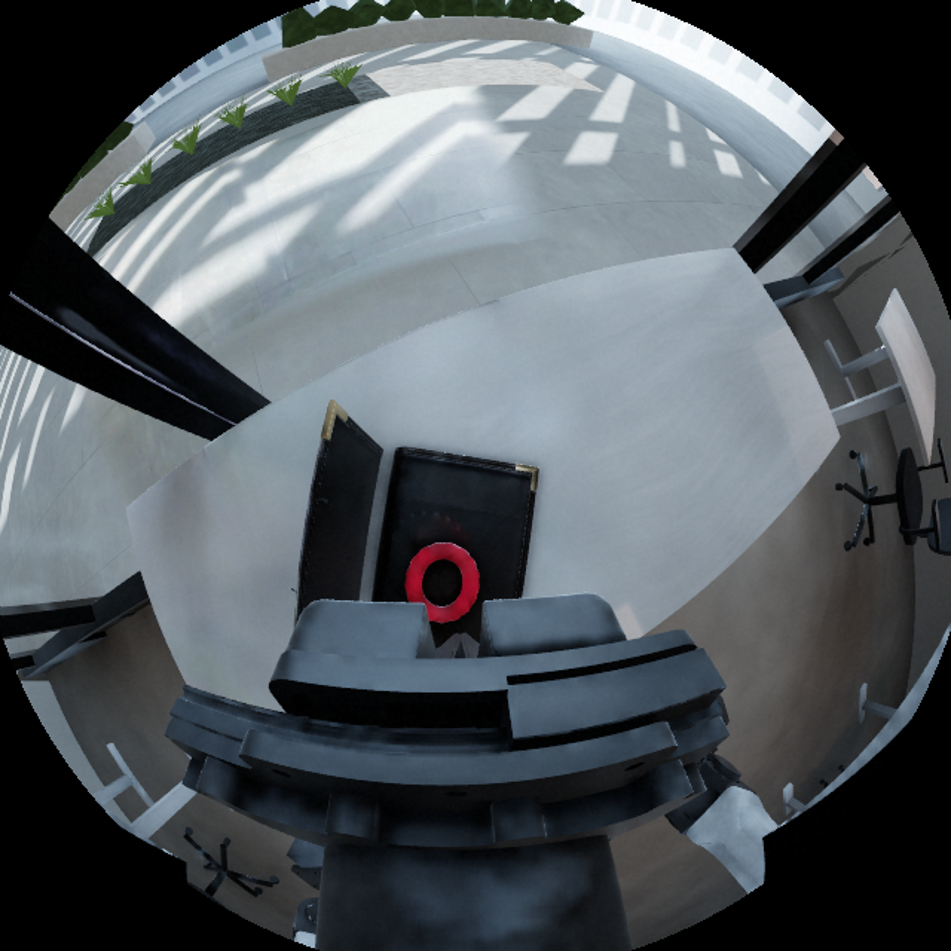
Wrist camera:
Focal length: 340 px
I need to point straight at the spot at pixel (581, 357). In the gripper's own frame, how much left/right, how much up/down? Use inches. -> 6.1in right / 4.2in up
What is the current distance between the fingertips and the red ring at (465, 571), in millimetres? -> approx. 178mm
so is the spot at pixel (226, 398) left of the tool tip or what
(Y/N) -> Y
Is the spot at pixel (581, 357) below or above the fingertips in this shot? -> above
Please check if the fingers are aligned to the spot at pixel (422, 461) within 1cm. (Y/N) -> N
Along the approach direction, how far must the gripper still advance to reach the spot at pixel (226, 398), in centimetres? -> approx. 29.8cm
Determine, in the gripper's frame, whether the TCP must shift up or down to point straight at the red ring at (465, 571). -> down
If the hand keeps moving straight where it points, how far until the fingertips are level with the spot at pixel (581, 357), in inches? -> approx. 11.9in
